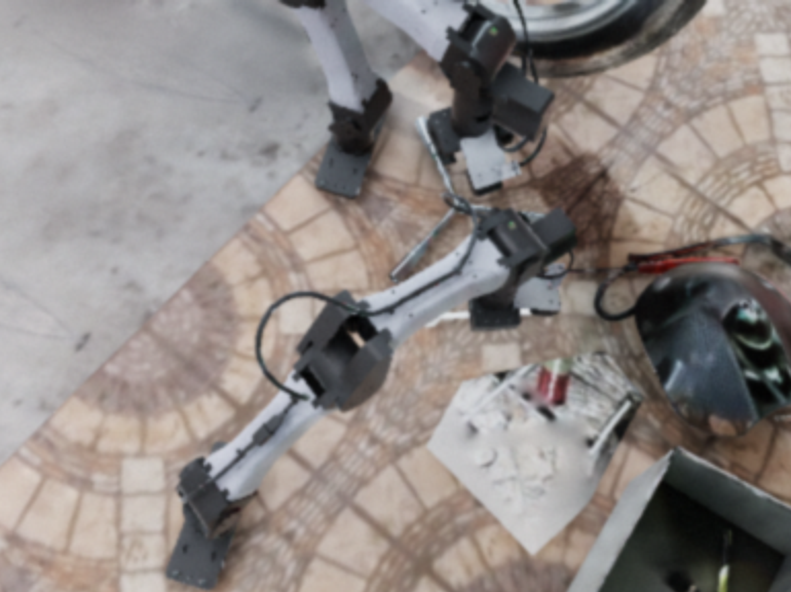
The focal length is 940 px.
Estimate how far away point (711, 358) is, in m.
1.31
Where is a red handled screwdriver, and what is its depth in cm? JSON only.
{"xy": [670, 264], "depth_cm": 145.1}
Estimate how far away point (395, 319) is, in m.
1.03
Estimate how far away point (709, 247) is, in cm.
148.4
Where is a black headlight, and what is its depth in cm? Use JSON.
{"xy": [728, 311], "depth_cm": 129.5}
